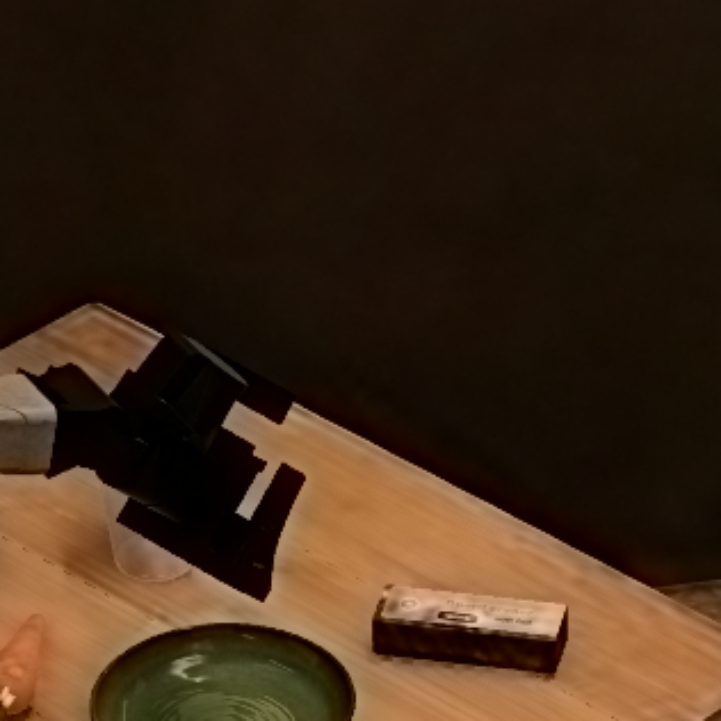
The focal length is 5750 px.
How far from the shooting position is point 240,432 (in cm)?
476.9

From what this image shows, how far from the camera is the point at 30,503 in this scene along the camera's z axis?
15.383 feet

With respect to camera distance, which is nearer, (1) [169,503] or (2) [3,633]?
(1) [169,503]

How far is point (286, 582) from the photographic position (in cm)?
458.5

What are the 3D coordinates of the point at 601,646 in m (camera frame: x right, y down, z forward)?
(0.189, 0.224, 4.501)

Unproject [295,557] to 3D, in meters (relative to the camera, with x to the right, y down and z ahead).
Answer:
(-0.052, 0.158, 4.614)

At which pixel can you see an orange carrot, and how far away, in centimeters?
[17, 662], 443.3 centimeters

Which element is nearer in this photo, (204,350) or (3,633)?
(204,350)

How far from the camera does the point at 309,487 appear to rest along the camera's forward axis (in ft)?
15.41

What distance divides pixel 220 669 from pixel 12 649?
0.16 metres

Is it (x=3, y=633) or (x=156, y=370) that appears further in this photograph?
(x=3, y=633)

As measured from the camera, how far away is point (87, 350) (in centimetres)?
488.0

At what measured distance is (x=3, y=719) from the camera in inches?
173.48

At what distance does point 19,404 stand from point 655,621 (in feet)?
2.11

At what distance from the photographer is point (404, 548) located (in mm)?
4621

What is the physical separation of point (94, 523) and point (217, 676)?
0.26 m

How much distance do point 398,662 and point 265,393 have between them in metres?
0.33

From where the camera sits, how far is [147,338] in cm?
489.3
